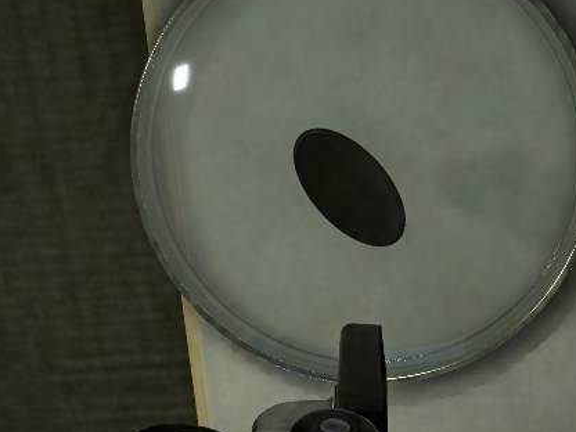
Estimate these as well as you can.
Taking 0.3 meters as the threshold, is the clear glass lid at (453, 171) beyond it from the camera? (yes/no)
yes
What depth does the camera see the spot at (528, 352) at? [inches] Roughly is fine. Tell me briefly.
Measured from the camera, the spot at (528, 352) is 19 inches away.
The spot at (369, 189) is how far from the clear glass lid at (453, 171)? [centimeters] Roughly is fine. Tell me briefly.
From the clear glass lid at (453, 171) to the spot at (369, 189) it is 5 centimeters.
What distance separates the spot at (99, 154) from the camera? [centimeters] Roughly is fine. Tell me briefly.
Looking through the camera, the spot at (99, 154) is about 97 centimeters away.
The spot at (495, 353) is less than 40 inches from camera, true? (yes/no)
yes
